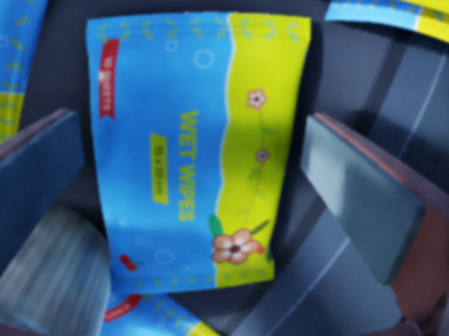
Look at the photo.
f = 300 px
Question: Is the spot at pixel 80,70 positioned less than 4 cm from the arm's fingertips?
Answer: No.

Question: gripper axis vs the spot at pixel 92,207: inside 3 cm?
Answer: No.

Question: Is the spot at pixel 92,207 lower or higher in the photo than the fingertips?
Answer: Lower.

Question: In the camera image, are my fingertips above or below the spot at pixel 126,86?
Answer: Below.

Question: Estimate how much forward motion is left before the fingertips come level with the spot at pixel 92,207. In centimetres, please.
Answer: Approximately 1.1 cm.

